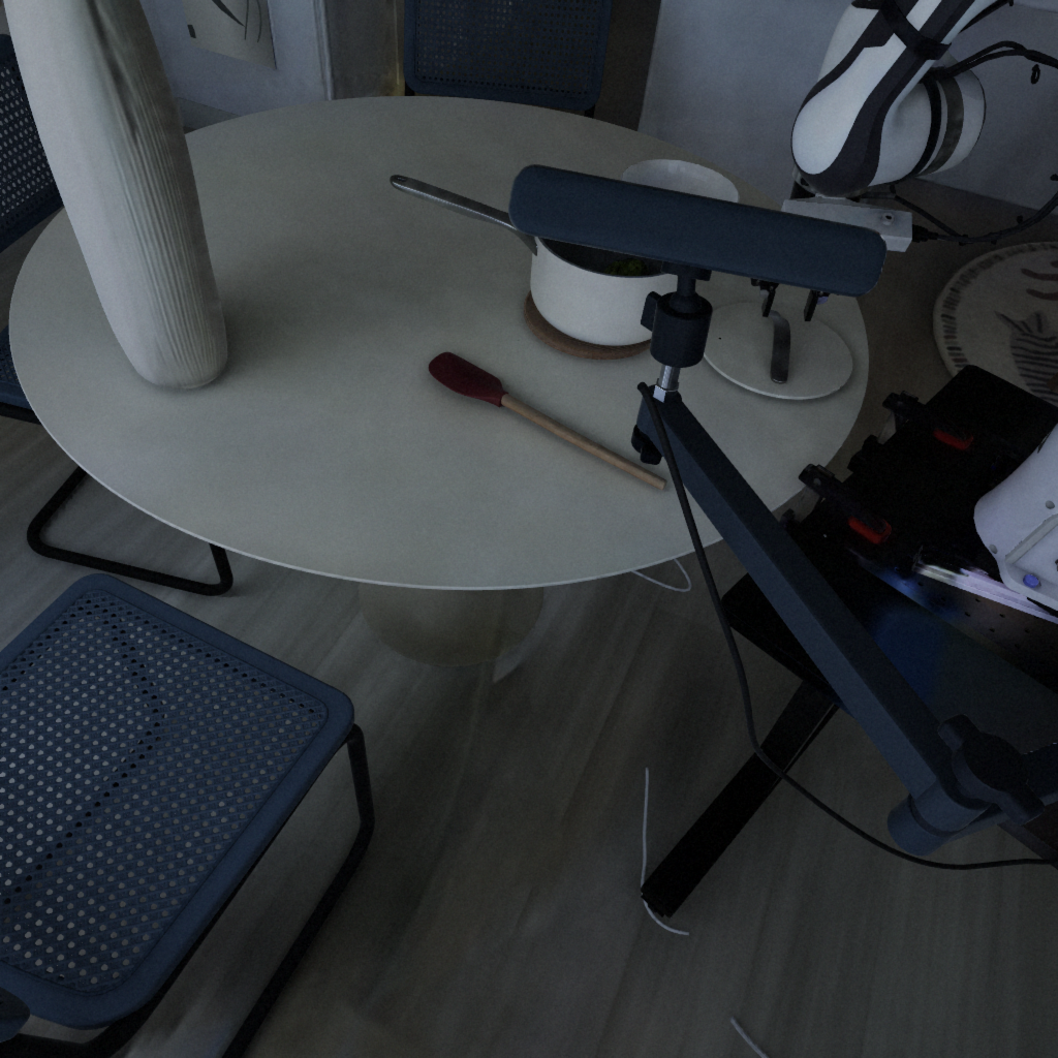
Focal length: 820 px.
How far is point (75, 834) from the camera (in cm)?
90.1
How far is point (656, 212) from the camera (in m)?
0.368
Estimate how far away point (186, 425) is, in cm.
88.8
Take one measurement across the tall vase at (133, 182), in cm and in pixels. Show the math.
Real span ≈ 12.7 cm
Edge pixels: (64, 204), (192, 165)
Span in the image = √((192 - 64)² + (204 - 165)²) = 134 px
